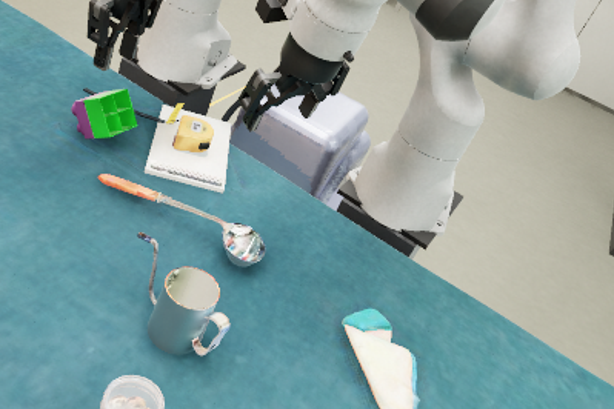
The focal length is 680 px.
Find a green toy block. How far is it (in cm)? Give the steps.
Position in the image: (120, 116)
Endpoints: (89, 120), (132, 107)
Size in pixels = √((132 − 89)² + (120 − 107)²) = 45 px
Real size ≈ 6.9 cm
Distance = focal length × real size ÷ size in pixels = 680 × 6.9 ÷ 45 = 104.3 cm
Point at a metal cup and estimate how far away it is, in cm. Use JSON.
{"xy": [183, 309], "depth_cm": 74.2}
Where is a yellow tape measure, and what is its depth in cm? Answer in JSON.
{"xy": [193, 136], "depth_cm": 107.8}
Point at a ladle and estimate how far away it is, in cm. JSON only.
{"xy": [250, 251], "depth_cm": 95.1}
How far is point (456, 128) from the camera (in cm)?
100.8
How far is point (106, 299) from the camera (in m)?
0.82
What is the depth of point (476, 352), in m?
0.93
